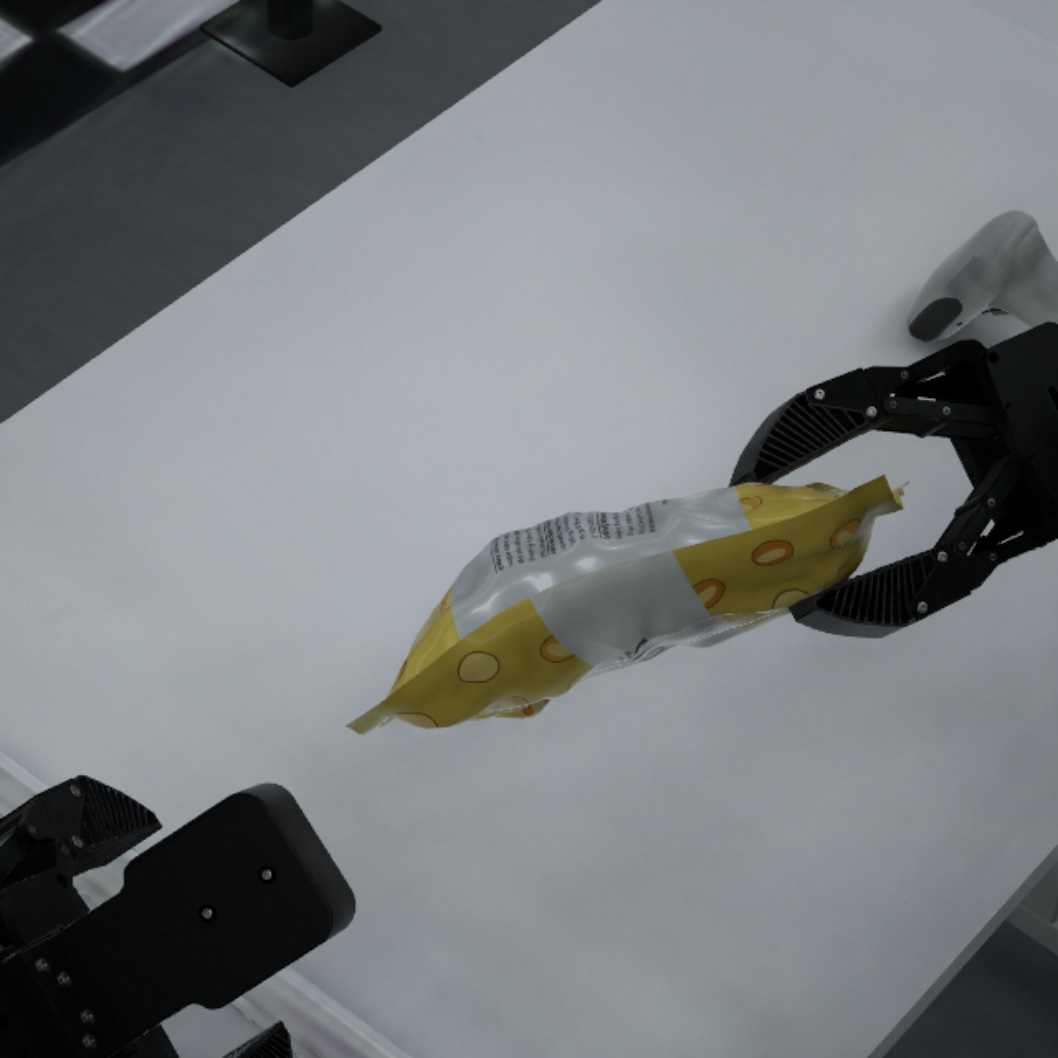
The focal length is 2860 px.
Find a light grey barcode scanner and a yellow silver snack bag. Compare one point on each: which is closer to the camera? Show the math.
Light grey barcode scanner: pixel (1027, 265), depth ~ 161.4 cm
Yellow silver snack bag: pixel (619, 577), depth ~ 114.1 cm
Comparison: 114.1 < 161.4
Closer: yellow silver snack bag
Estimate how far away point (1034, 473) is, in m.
1.240
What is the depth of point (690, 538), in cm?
113.5
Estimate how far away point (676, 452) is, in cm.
160.1
